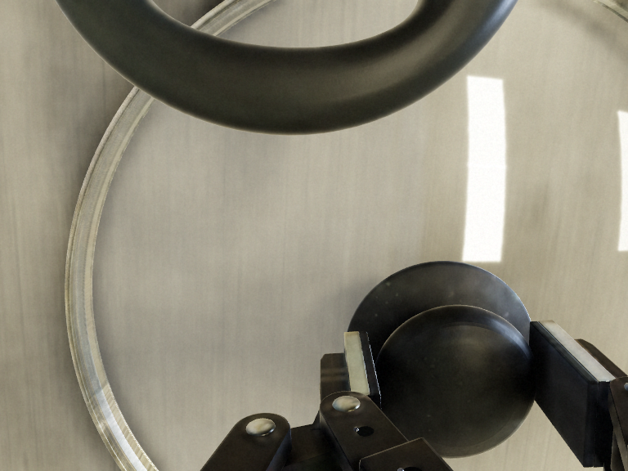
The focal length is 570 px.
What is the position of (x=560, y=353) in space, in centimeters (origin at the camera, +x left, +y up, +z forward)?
(-6.2, -3.0, 14.1)

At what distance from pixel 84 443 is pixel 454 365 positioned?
0.156 metres

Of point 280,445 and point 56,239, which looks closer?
point 280,445

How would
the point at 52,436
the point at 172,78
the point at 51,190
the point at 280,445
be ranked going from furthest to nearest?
1. the point at 52,436
2. the point at 51,190
3. the point at 280,445
4. the point at 172,78

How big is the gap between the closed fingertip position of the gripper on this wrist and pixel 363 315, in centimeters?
2.7

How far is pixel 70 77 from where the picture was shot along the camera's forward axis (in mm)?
190

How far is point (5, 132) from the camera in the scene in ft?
0.637

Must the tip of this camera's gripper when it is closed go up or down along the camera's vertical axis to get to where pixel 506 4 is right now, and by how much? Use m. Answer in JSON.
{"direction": "up", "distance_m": 0.071}

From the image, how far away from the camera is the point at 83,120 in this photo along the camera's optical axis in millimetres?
193

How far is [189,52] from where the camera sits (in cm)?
8.2

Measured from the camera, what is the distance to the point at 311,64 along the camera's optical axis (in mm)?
82

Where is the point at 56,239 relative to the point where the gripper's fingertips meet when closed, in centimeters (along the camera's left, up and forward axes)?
(13.1, 3.5, 3.6)

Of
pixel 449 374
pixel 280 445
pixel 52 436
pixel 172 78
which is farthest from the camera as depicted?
pixel 52 436

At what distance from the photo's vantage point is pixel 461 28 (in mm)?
83

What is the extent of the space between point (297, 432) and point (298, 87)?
7.5cm

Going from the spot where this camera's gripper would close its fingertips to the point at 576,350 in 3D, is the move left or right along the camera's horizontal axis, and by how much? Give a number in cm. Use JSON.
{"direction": "right", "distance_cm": 2.7}

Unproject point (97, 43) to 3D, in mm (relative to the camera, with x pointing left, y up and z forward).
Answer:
(32, 28, 84)

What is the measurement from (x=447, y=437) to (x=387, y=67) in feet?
0.354

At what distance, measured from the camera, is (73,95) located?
0.191m

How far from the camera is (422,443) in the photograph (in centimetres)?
9.9

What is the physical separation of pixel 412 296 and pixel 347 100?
3.74 inches

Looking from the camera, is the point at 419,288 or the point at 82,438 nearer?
the point at 419,288

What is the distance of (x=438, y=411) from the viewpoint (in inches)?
5.86

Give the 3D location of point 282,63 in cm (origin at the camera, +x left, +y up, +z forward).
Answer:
(0.5, 2.5, 8.2)

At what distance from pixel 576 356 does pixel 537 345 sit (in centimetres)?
1.8

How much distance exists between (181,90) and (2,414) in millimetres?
193

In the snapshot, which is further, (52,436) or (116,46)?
(52,436)
